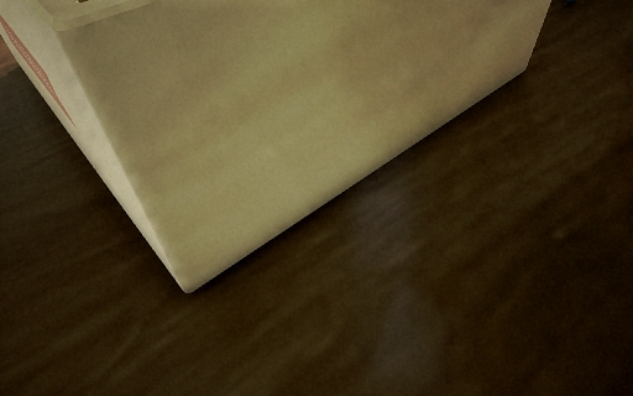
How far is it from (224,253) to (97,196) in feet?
0.15

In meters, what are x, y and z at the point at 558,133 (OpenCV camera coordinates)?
(0.072, -0.019, 0.130)

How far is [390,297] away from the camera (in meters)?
0.10

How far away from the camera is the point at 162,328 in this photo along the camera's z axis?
0.09 meters

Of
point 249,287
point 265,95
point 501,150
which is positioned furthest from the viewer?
point 501,150

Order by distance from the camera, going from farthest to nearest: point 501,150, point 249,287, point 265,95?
1. point 501,150
2. point 249,287
3. point 265,95

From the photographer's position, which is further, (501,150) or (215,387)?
(501,150)

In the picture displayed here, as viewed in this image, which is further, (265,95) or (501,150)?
(501,150)

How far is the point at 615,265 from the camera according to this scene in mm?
98

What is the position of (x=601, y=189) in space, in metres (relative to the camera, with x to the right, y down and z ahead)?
(0.075, -0.002, 0.114)

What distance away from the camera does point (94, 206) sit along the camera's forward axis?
11.6cm

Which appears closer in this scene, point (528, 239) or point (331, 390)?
point (331, 390)

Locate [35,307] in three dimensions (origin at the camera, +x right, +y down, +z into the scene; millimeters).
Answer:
(-62, 24, 96)

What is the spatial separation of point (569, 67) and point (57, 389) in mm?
175

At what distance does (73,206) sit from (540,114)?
13.9cm

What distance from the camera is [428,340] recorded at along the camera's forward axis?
8.8 cm

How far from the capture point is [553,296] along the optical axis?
3.69 inches

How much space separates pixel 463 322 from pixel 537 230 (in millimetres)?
33

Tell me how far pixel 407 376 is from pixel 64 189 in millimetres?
101

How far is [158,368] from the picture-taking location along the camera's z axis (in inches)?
3.39

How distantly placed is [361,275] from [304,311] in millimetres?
15

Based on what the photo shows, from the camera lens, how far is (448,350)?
0.09m

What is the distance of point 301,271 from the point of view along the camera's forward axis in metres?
0.10
